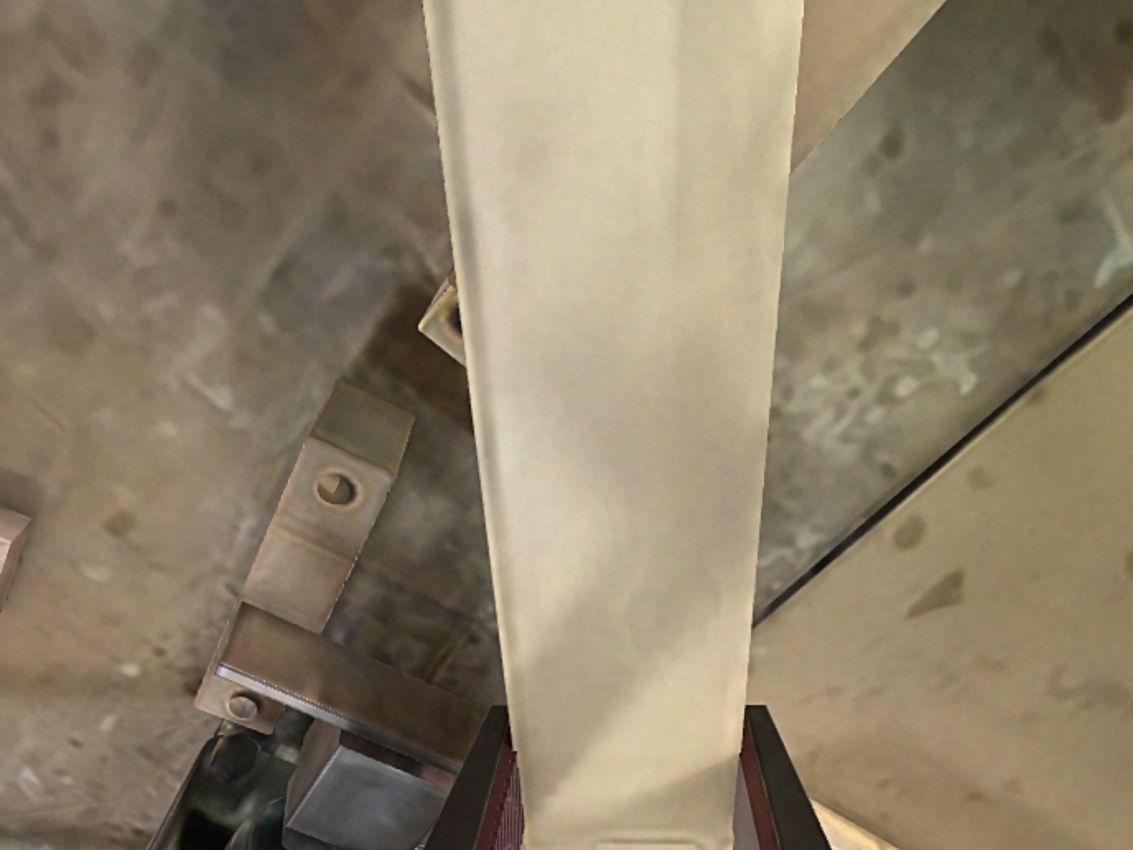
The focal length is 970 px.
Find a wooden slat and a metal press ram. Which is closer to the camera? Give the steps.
Wooden slat: pixel (840, 829), depth ≈ 36.2 cm
Metal press ram: pixel (382, 751), depth ≈ 27.2 cm
Depths: 27.2 < 36.2
Closer to the camera: metal press ram
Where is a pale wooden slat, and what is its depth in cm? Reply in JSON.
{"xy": [669, 206], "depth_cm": 12.2}
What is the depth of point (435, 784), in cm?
27.4
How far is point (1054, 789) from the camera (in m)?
0.360
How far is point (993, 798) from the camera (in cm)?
36.3
